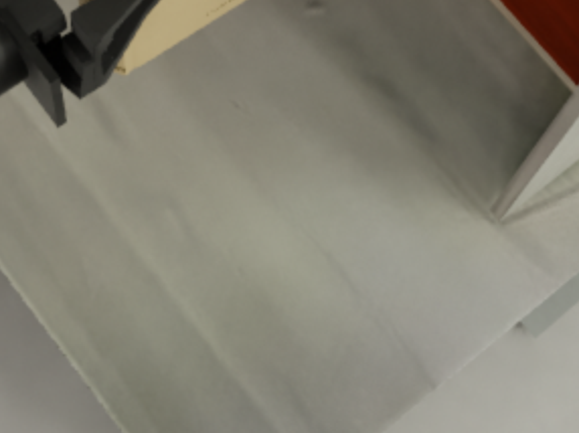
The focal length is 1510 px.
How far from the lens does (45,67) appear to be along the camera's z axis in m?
0.730

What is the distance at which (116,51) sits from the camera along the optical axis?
2.582ft

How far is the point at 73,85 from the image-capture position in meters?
0.781

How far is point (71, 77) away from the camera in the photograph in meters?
0.780
